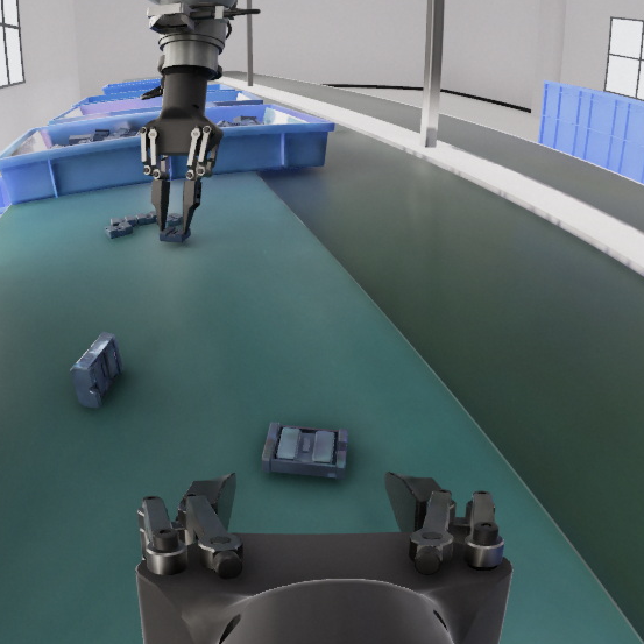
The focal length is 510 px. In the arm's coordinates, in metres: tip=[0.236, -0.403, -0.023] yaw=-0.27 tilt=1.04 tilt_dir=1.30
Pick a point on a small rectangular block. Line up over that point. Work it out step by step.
Small rectangular block: at (312, 445)
Spot straight below the gripper: (308, 519)
Offset right in the image ≈ 0.003 m
Offset up in the image ≈ 0.044 m
Image right, in the arm's axes = (cos(yaw), sin(yaw)) = (cos(-0.27), sin(-0.27)) = (0.964, -0.267)
Image up, in the arm's axes = (-sin(yaw), cos(yaw)) = (0.267, 0.964)
Move = offset right × image right + offset up × image up = 0.003 × (0.964, -0.267) + 0.044 × (0.267, 0.964) = (0.015, 0.042) m
Target = tip + move = (0.236, -0.403) + (0.015, 0.042) = (0.251, -0.361) m
Length of the move = √(0.015² + 0.042²) = 0.045 m
Lined up already (within 0.02 m)? 0.045 ≥ 0.02, so no
